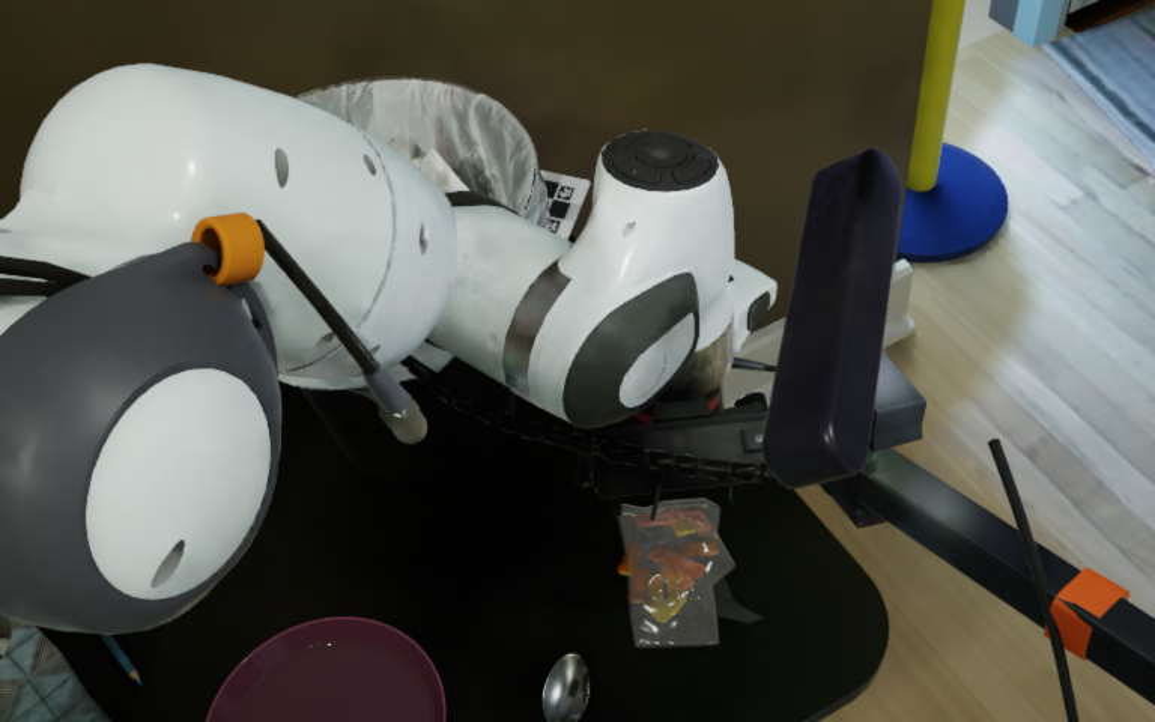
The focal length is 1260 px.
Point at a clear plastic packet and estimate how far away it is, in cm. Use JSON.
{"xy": [695, 593], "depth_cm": 100.8}
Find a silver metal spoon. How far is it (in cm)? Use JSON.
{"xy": [563, 707], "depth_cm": 97.2}
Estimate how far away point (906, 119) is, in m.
1.86
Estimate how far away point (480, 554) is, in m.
1.07
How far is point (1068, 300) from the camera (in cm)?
218.4
